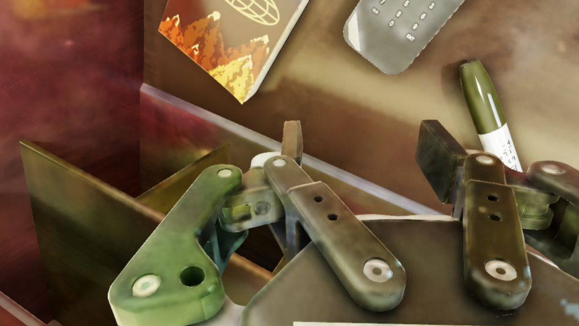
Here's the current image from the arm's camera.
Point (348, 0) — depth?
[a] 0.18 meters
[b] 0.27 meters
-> b
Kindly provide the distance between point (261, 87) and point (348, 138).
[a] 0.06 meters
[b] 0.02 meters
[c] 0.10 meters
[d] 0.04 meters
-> c
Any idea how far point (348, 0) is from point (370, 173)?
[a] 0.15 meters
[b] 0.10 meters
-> a
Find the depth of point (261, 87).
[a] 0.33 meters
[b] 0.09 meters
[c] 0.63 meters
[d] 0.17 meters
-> a
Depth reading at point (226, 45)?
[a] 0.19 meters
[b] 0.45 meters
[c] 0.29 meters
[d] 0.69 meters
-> c
